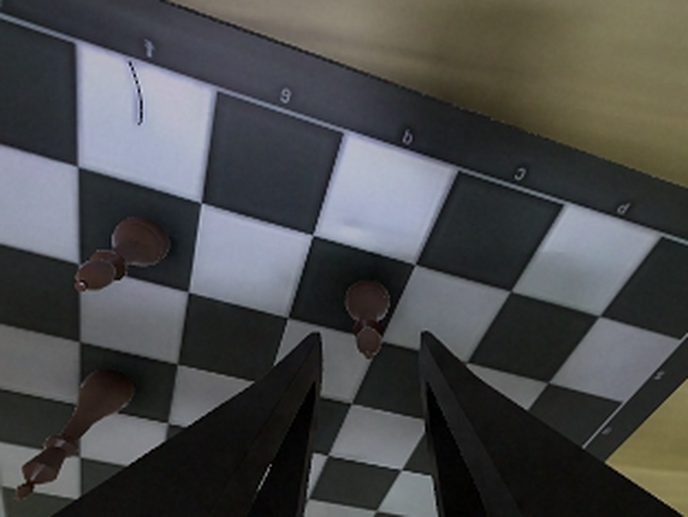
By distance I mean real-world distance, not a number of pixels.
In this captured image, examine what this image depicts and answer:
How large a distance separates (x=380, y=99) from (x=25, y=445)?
21.9 cm

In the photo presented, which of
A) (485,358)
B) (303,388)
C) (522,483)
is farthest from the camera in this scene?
(485,358)

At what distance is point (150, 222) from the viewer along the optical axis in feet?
0.39

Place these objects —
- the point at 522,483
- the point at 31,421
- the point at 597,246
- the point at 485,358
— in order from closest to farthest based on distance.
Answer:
the point at 522,483 < the point at 597,246 < the point at 485,358 < the point at 31,421

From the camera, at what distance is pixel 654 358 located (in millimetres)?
133

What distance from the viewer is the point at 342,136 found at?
10.4 centimetres

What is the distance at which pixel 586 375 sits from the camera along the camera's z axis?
0.460ft

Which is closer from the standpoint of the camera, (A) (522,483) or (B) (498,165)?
(A) (522,483)

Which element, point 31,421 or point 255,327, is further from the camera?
point 31,421

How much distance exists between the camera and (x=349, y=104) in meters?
0.10

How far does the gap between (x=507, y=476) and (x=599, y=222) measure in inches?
3.83

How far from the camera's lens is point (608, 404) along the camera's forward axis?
0.481ft

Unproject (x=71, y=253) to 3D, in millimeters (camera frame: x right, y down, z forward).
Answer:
(-91, -2, 131)

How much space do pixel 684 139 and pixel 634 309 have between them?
0.206 ft

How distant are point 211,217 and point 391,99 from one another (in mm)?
68

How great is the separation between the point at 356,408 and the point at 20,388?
0.14 m

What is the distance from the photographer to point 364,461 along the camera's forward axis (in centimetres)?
17.4

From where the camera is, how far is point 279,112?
4.04 inches

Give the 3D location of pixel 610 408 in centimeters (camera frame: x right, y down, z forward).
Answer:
(11.7, 6.5, 14.8)

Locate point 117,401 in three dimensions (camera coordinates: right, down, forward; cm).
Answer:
(-8.7, 5.5, 15.1)

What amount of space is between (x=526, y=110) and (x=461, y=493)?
115 millimetres

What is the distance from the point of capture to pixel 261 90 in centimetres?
10.0

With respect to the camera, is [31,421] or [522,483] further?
[31,421]
